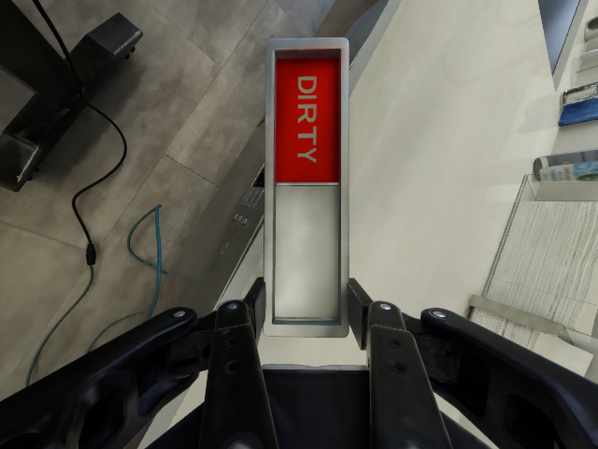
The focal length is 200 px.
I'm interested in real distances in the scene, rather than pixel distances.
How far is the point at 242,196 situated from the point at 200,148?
2.510ft

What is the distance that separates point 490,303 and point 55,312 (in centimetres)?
129.1

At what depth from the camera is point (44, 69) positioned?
464mm

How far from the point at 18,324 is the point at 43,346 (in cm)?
11.0

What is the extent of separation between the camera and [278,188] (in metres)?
0.123

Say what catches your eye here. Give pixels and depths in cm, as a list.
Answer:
- cable (150, 309): 39.1 cm
- blue sponge (572, 114): 53.0 cm
- grey napkin holder (538, 321): 31.9 cm
- dirty sign (306, 99): 12.7 cm

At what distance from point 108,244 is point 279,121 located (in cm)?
98.6

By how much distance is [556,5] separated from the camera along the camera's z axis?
62.9cm

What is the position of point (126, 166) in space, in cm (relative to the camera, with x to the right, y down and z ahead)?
(-66.5, -22.2, 78.5)

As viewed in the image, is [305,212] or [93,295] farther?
[93,295]

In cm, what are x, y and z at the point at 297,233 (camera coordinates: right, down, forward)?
(-0.1, 0.5, 12.2)

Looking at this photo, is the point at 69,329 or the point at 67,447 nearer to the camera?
the point at 67,447

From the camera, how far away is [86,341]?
784 mm

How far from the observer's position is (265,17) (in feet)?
3.183

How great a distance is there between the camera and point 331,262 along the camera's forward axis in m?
0.121

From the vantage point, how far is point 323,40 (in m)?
0.121

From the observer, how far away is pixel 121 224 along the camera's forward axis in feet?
2.615

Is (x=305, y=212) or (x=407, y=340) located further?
(x=305, y=212)
